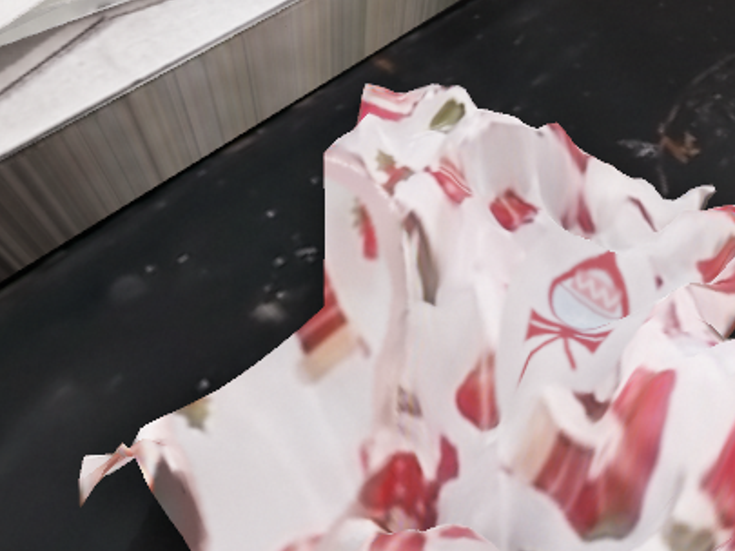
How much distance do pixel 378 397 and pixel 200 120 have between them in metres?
0.091

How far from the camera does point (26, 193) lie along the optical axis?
12.7 cm

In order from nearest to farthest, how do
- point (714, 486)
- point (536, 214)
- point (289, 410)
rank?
point (714, 486)
point (289, 410)
point (536, 214)

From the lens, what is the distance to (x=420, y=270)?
0.127 metres

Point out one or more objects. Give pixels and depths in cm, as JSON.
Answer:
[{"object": "crumpled festive tissue", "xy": [343, 470], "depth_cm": 10.2}]

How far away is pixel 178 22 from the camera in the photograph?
142mm

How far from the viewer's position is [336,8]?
16.0cm

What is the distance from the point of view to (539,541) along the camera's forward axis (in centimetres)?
9.5

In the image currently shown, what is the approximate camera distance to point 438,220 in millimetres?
126

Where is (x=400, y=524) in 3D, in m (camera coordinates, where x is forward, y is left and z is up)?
(0.100, -0.006, -0.046)

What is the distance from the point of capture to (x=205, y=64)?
140 mm

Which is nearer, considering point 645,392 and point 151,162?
point 645,392

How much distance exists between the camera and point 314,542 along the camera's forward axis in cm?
9.2

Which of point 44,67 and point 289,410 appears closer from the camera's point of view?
point 289,410

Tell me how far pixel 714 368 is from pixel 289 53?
0.427 ft

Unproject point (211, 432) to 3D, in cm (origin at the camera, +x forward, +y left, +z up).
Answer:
(9.9, 2.9, -2.9)

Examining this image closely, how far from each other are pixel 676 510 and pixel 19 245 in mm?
149

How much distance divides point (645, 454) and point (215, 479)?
7.2 cm
